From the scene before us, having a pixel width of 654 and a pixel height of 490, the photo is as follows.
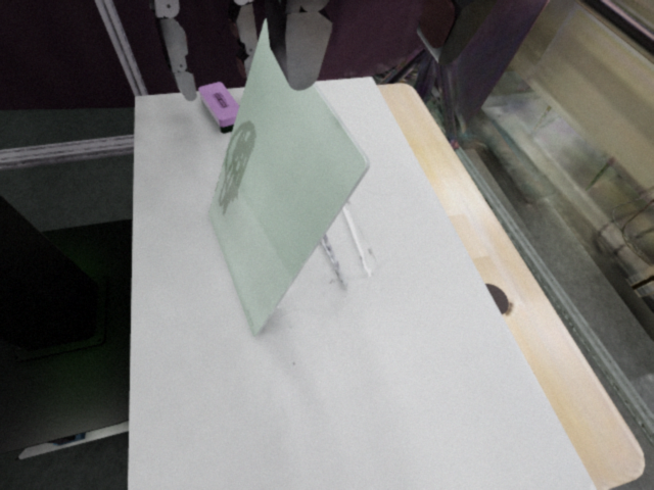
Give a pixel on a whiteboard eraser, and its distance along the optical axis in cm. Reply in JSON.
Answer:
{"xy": [219, 108], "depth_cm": 64.1}

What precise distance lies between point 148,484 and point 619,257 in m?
1.709

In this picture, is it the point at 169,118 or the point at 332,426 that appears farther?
the point at 169,118

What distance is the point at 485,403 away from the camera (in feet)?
1.449

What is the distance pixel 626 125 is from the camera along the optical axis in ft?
4.080

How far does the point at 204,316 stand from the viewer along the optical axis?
467 mm

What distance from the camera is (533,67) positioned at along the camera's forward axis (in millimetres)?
1570

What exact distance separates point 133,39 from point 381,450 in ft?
5.245

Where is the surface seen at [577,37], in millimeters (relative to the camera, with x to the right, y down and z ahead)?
(976, -809, 1358)

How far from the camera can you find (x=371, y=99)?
0.748 metres

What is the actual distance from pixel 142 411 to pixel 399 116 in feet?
2.283

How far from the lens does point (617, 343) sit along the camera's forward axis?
1193 millimetres

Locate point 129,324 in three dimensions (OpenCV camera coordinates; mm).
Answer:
(-463, 185, 816)

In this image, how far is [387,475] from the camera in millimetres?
392

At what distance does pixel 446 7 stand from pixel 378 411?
41.0cm

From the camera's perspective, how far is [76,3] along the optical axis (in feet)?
4.014

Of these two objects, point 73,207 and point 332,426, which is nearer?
point 332,426

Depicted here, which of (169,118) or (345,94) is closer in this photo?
(169,118)
